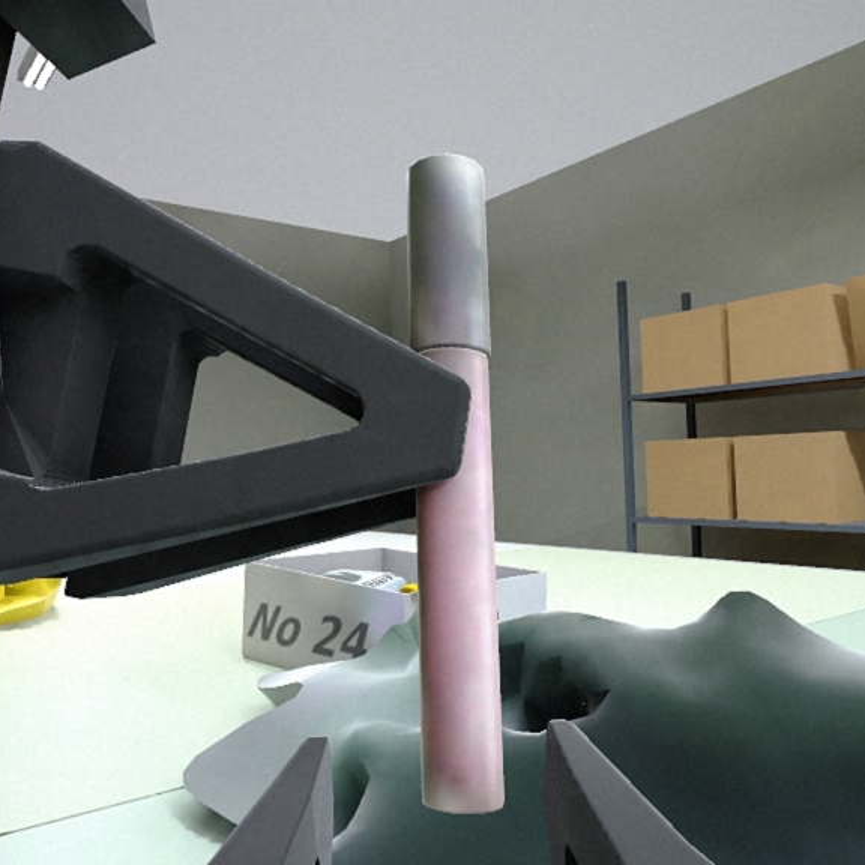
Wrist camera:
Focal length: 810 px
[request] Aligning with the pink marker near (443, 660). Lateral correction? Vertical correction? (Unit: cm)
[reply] 0.1 cm right; 0.9 cm up
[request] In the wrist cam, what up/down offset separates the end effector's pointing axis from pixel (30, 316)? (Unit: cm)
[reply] 5.4 cm up
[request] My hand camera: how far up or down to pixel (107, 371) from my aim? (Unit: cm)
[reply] 4.3 cm up
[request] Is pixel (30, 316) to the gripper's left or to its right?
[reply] left
